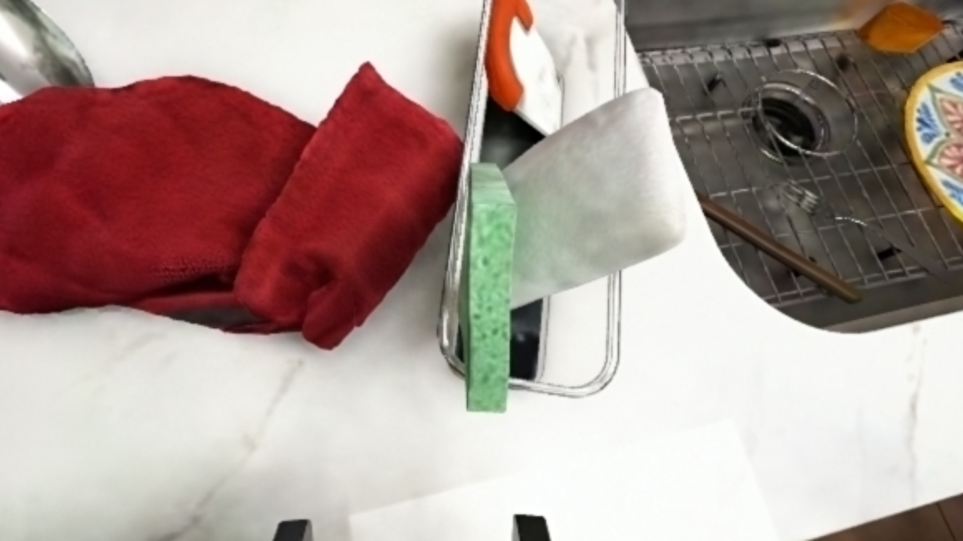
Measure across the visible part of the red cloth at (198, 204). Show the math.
True span ≈ 12.5 cm
Edges: (185, 321), (212, 81)
Span in pixels = √((212 − 185)² + (321 − 81)²) = 242 px
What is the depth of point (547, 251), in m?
0.232
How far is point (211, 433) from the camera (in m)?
0.249
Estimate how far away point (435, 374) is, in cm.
27.0
